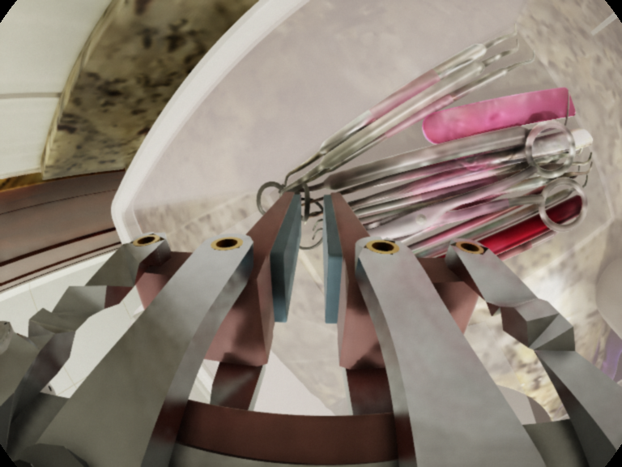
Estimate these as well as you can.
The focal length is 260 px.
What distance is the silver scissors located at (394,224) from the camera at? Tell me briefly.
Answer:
Looks like 0.106 m.
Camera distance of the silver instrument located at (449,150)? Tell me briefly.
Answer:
Approximately 0.091 m.
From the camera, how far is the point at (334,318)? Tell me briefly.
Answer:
That's 0.060 m.
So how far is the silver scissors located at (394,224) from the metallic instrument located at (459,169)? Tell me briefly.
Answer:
About 0.038 m apart.
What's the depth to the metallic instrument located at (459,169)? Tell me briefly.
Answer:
Roughly 0.094 m.
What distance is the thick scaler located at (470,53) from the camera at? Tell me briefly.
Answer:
I'd estimate 0.077 m.
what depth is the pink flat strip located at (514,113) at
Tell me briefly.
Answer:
Approximately 0.078 m.
